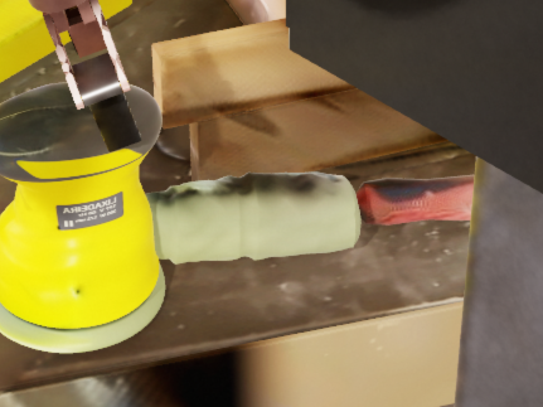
[request] Does the point at (54, 242) sit beyond the 70 inches mark from the camera? (Y/N)
[reply] N
[request] Does the point at (258, 6) sit beyond the 70 inches mark from the camera? (Y/N)
[reply] N
[request] Does the point at (91, 121) sit beyond the 20 inches mark from the camera? (Y/N)
[reply] Y
[request] Does the point at (154, 301) sit beyond the 20 inches mark from the camera? (Y/N)
[reply] Y
[request] Does the point at (304, 166) sit beyond the 25 inches mark from the camera? (Y/N)
[reply] Y
[request] Does the point at (214, 61) sit beyond the 18 inches mark from the camera? (Y/N)
[reply] Y
